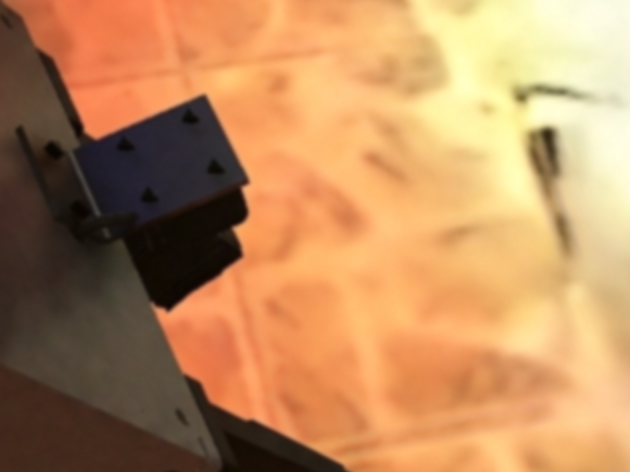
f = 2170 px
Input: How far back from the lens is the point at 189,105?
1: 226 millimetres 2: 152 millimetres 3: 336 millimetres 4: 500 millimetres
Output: 4
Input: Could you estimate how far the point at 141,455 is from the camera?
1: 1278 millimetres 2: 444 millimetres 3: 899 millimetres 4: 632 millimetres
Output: 2
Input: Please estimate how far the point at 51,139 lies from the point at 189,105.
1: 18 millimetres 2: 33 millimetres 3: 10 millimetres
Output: 2
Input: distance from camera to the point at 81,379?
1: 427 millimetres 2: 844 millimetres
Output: 1
